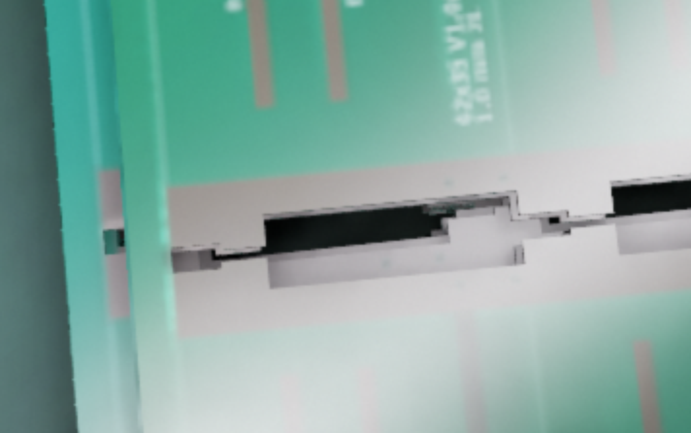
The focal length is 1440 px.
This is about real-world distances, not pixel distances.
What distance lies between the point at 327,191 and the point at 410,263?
12 millimetres

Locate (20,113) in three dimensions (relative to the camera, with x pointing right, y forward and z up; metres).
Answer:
(-0.039, 0.175, 0.012)

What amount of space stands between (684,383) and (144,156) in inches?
2.33

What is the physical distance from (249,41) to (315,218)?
0.031 metres

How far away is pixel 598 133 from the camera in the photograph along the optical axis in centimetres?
14.8

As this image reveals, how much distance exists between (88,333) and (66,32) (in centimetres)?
3.2

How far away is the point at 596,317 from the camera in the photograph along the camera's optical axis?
14.6 cm

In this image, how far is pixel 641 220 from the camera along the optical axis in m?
0.152

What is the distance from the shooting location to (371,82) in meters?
0.148

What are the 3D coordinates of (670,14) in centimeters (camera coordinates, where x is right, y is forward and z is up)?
(3.4, 14.9, 2.1)

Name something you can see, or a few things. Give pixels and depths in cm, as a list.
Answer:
- green panel [78, 142]: 15.1 cm

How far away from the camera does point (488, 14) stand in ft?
0.489

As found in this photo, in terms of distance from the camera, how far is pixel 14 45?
0.576 ft

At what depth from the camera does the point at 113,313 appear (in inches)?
5.86

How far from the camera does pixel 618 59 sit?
14.9 centimetres
